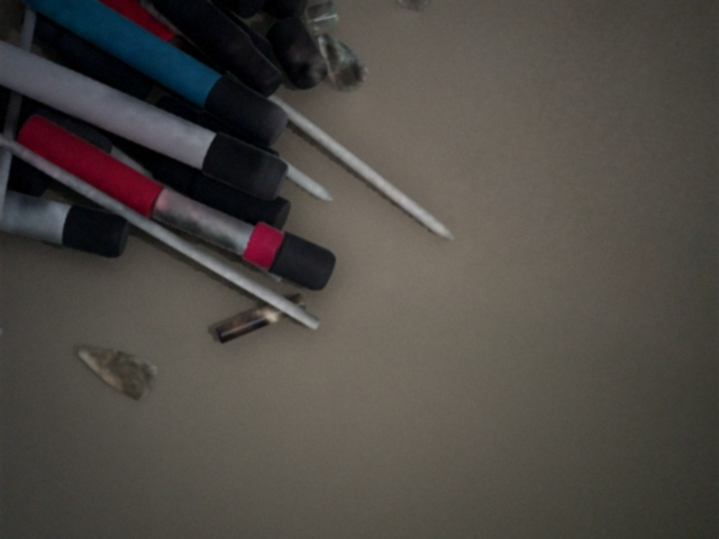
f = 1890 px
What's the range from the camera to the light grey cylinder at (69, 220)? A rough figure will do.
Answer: 0.45 metres.
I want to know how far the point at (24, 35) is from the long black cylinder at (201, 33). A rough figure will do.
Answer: 0.05 metres.
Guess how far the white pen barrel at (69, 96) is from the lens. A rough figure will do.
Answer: 0.46 metres.
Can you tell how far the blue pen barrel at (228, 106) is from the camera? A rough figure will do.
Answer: 0.46 metres.
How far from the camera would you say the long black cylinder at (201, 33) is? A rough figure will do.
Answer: 0.47 metres.
